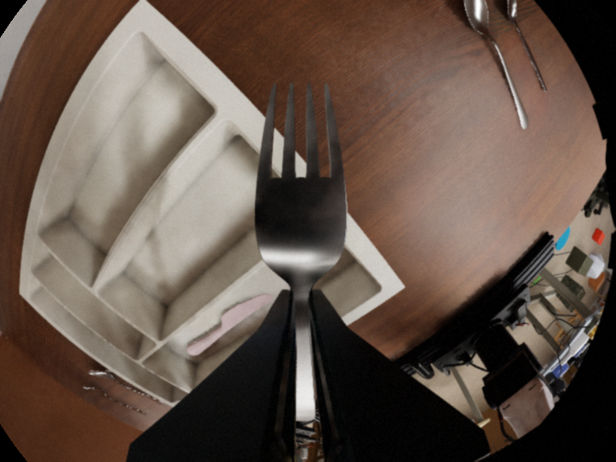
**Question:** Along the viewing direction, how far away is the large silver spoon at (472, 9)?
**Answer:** 0.143 m.

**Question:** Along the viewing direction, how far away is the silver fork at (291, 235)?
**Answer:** 0.072 m.

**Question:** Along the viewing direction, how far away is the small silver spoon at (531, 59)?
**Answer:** 0.167 m.

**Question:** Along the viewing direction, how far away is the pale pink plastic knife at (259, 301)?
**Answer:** 0.277 m.

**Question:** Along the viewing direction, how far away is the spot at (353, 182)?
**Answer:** 0.229 m.

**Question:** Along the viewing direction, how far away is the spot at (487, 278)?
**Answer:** 0.317 m.

